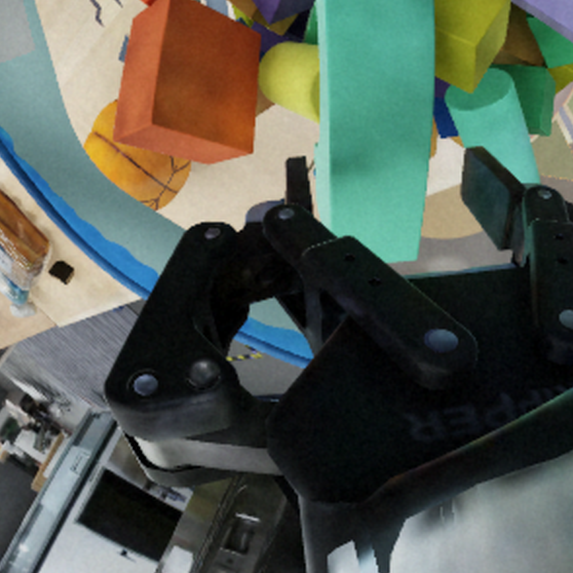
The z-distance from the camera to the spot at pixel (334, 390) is 7.5 cm.
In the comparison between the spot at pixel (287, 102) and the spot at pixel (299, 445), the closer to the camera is the spot at pixel (299, 445).
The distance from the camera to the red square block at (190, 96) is 20.8 cm.
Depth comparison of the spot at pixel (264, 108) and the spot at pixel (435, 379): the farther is the spot at pixel (264, 108).
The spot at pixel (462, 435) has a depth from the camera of 6.5 cm.
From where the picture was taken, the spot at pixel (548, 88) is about 22.0 cm away.
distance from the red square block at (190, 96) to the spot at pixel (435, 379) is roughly 18.8 cm
